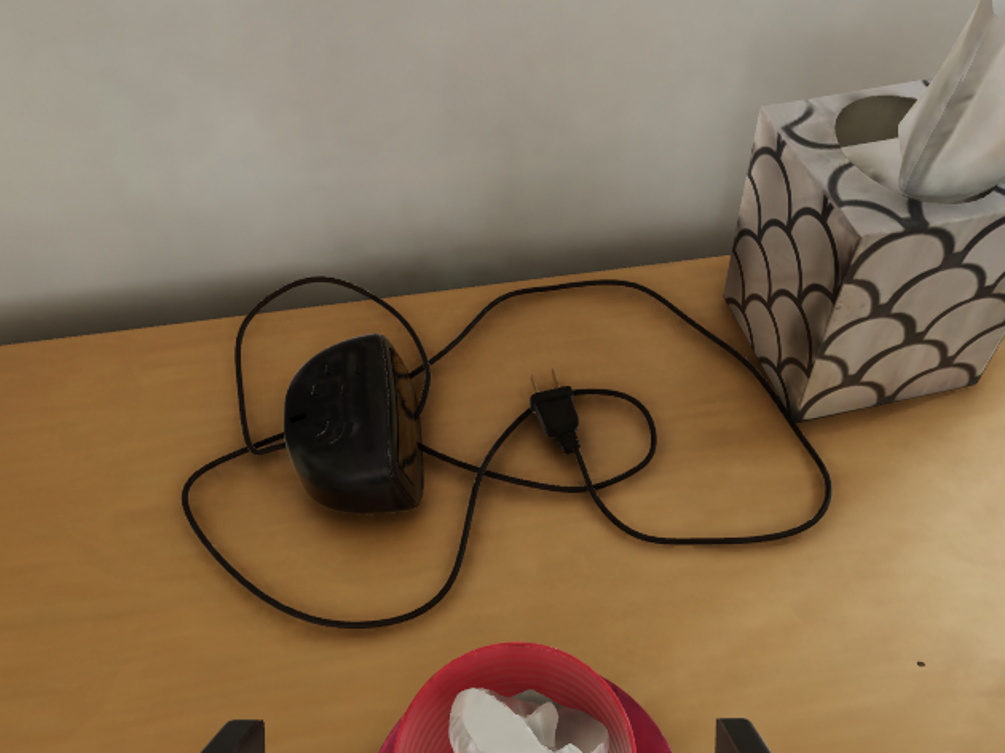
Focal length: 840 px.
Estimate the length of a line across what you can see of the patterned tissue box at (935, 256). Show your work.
True size: about 16.3 cm
Edges: (847, 92), (990, 359)
Size in the image = sqrt((990 - 847)^2 + (359 - 92)^2) = 303 px
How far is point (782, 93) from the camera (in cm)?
51.6
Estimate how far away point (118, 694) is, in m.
0.388
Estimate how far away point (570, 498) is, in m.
0.445
